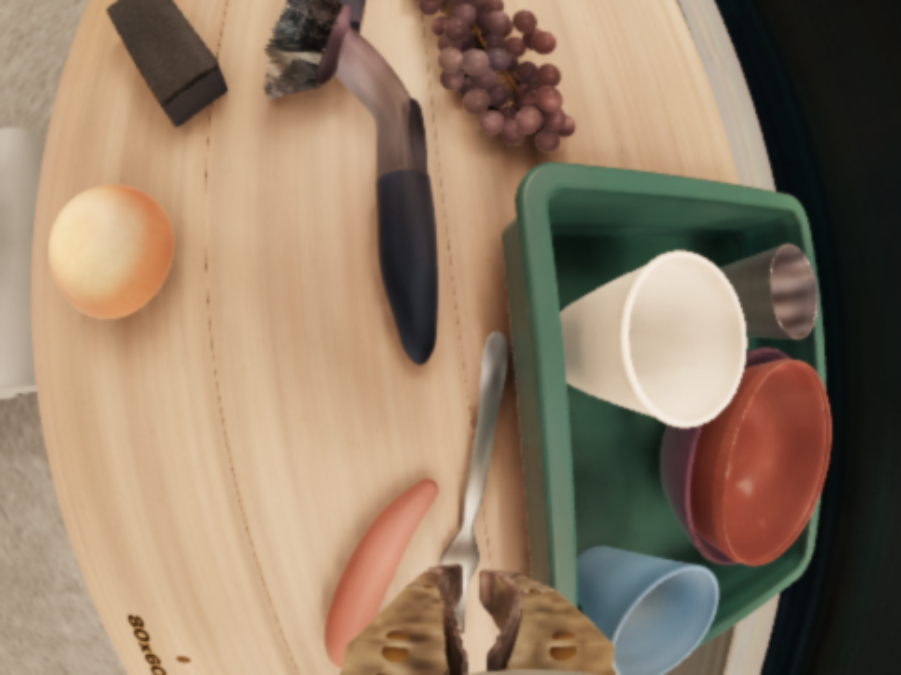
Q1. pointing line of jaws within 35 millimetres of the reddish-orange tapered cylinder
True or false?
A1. false

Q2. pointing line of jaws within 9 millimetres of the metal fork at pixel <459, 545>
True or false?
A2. false

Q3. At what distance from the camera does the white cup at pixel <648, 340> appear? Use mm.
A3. 276

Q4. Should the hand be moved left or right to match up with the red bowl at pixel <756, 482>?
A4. right

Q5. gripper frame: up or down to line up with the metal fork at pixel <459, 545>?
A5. down

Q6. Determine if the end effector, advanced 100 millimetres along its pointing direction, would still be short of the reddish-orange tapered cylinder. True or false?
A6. false

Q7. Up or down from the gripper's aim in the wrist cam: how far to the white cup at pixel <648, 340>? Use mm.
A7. up 115

